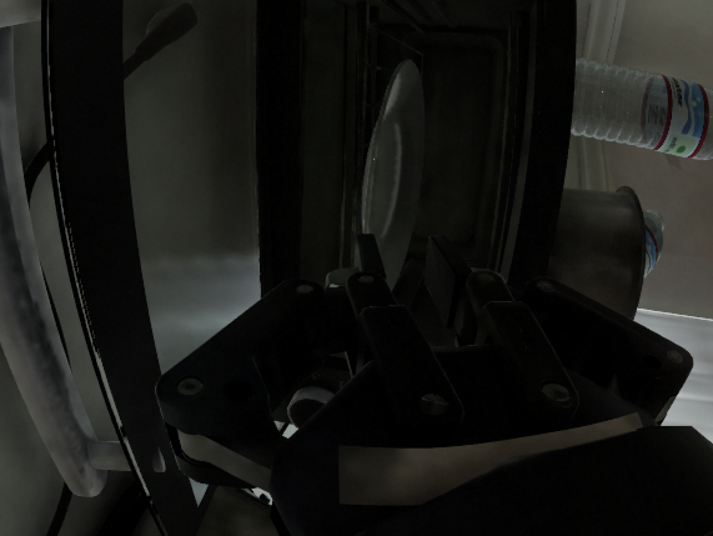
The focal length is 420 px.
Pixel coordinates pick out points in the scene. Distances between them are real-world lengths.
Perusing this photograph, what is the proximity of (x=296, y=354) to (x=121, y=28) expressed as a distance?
4.16 inches

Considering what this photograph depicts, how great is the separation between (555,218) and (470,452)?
7.88 inches

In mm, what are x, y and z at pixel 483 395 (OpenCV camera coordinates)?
(27, 27, 83)

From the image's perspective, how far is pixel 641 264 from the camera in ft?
0.829

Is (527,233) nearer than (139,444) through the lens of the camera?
No

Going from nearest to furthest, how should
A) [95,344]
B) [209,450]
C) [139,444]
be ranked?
[209,450], [95,344], [139,444]

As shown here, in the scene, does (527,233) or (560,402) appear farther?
(527,233)

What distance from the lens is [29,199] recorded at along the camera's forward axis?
0.125 meters

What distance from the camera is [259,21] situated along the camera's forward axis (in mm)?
199

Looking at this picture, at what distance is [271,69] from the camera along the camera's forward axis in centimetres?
22.4

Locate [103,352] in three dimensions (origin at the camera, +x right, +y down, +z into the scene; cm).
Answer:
(-7.0, 2.5, 10.2)

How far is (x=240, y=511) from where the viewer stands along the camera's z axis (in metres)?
0.200

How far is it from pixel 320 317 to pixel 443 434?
5.6 cm

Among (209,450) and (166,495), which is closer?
(209,450)

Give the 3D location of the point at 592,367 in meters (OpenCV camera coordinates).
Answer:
(0.074, 0.032, 0.116)

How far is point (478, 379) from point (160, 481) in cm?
12.7

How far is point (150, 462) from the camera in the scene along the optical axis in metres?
0.130

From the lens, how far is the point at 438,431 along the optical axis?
0.068m

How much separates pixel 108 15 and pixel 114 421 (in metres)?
0.121

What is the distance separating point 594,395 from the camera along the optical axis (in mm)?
82

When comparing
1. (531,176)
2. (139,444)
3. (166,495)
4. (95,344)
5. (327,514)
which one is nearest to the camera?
(327,514)

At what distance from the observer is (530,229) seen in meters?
0.236

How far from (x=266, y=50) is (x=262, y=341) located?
7.50 inches
